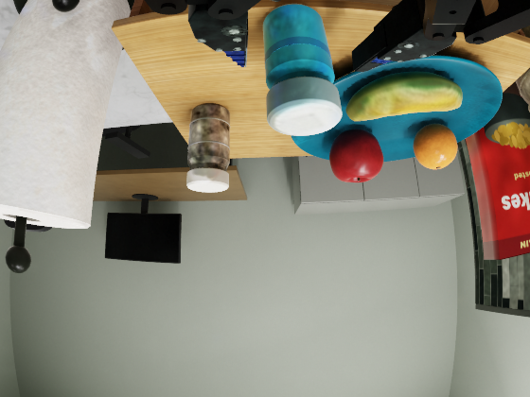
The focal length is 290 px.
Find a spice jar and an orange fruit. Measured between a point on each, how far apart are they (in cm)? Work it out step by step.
Spice jar: at (217, 136), depth ≈ 28.5 cm
Orange fruit: at (442, 147), depth ≈ 29.0 cm
Offset across the image ≈ 26.6 cm
Depth offset = 29.0 − 28.5 = 0.5 cm
Distance = √(offset across the image² + depth offset²) = √(26.6² + 0.5²) = 26.6 cm
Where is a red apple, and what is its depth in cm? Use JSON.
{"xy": [362, 161], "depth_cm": 31.5}
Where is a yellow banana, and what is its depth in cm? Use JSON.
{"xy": [380, 97], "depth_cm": 22.1}
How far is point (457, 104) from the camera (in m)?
0.214
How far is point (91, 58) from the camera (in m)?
0.238
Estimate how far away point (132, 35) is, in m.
0.192
